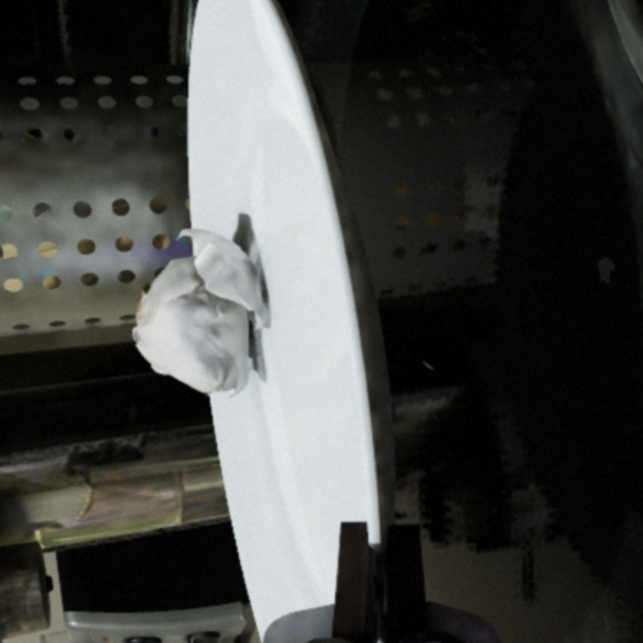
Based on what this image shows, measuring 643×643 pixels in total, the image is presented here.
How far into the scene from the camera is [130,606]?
94.3 cm

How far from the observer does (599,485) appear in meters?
0.222

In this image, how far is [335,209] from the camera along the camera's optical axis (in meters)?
0.173

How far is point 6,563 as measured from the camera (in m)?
0.688

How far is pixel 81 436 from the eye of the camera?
712 mm

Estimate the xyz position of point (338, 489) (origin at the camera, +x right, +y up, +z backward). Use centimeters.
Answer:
(0.5, -4.6, -25.0)

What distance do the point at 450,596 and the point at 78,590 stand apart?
0.699m

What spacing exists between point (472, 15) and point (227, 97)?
8.1 centimetres

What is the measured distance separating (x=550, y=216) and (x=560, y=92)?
0.030m

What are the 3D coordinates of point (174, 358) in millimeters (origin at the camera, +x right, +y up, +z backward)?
(-50, -13, -325)

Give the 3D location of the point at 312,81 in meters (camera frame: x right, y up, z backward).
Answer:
(-0.003, 0.108, -0.434)

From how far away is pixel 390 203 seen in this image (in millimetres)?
349

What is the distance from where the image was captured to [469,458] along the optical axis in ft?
0.986

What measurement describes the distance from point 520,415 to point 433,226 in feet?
0.256

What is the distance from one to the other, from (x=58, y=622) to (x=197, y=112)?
131.0 centimetres

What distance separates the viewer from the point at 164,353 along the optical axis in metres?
0.325

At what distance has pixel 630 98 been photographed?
7.45 inches
